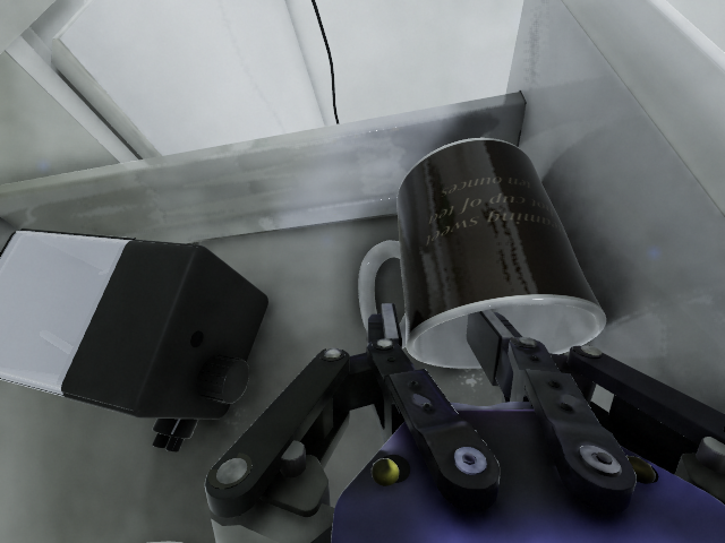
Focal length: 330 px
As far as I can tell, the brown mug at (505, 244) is 13.7 cm from the camera.
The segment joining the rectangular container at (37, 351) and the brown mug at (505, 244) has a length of 23.4 cm.
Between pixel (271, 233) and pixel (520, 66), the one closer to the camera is pixel (520, 66).
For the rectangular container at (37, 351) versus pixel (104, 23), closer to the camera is the rectangular container at (37, 351).
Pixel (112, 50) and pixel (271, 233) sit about 17.7 cm from each other.
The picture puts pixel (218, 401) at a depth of 18.2 cm.
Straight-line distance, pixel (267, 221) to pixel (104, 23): 18.3 cm.
